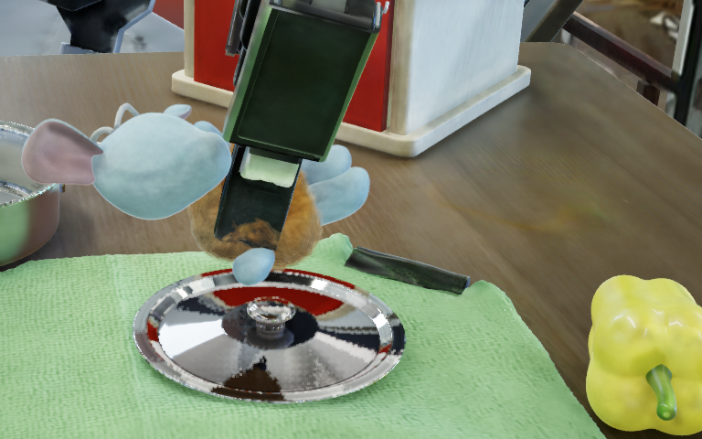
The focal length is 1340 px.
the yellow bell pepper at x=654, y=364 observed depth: 43.7 centimetres
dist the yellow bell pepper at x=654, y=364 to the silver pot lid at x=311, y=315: 12.6 centimetres
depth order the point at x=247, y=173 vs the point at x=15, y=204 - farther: the point at x=15, y=204
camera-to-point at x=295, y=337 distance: 47.4 centimetres
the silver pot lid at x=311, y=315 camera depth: 48.9 centimetres
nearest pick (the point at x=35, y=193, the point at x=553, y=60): the point at x=35, y=193
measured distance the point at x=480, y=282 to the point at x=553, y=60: 32.2 centimetres
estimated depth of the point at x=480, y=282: 52.7 centimetres
